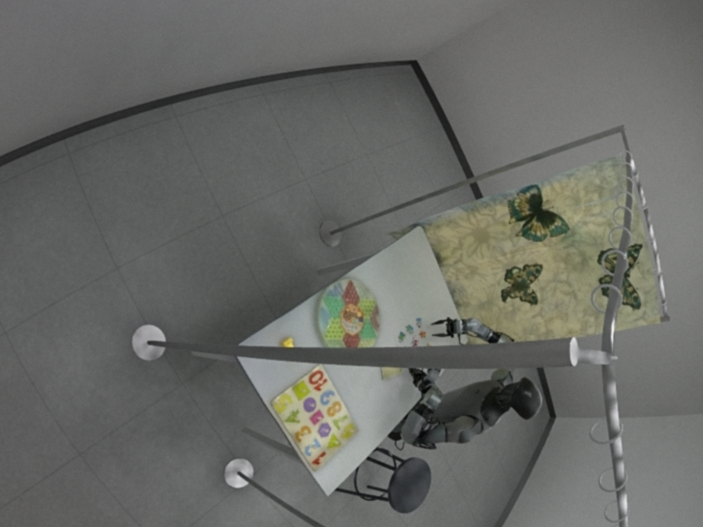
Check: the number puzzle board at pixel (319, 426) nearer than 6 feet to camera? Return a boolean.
true
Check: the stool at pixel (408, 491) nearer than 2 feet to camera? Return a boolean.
false
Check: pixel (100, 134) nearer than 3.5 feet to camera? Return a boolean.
false
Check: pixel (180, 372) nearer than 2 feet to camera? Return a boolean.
false
